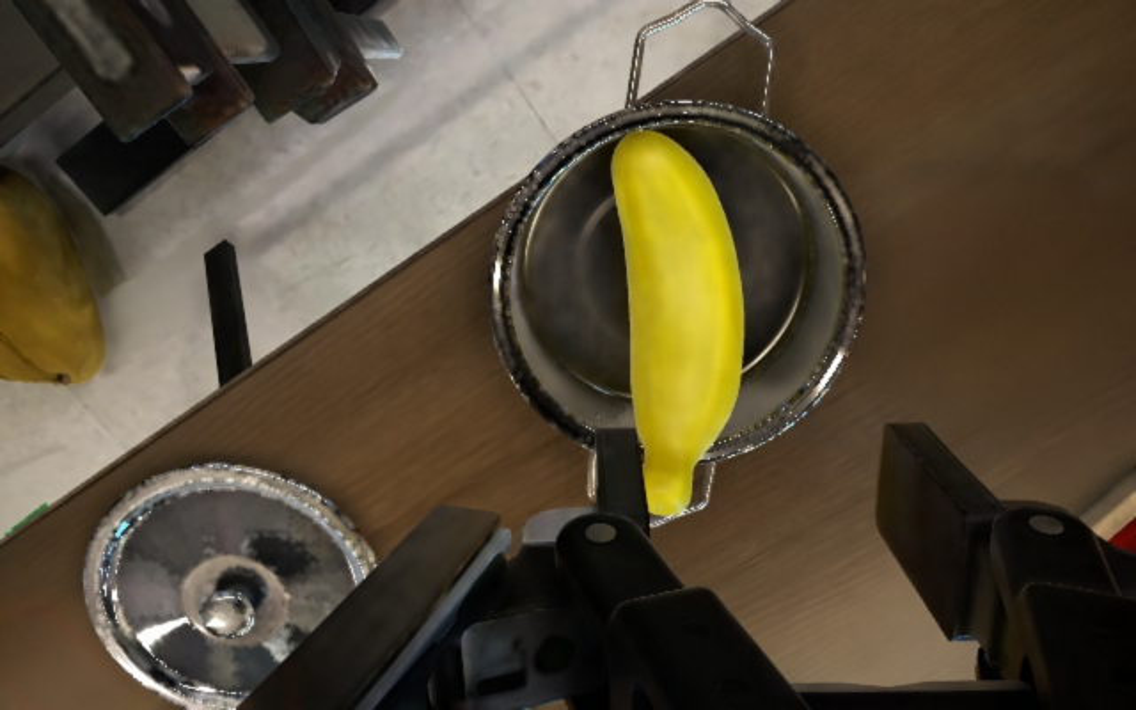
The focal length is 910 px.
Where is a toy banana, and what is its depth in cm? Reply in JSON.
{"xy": [678, 220], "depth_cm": 23.4}
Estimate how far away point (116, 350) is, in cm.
101.6
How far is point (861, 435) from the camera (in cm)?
28.7
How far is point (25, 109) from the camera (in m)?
0.204
